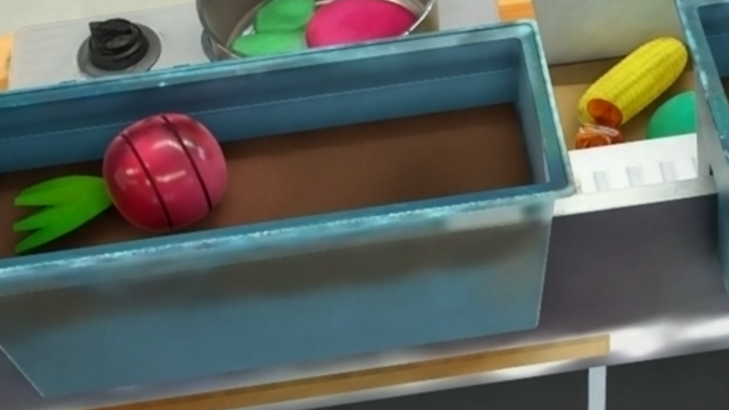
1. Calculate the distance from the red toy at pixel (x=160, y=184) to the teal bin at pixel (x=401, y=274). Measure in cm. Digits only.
10.7
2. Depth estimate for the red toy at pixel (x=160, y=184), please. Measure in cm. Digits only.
59.1
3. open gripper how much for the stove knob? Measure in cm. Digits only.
3.6
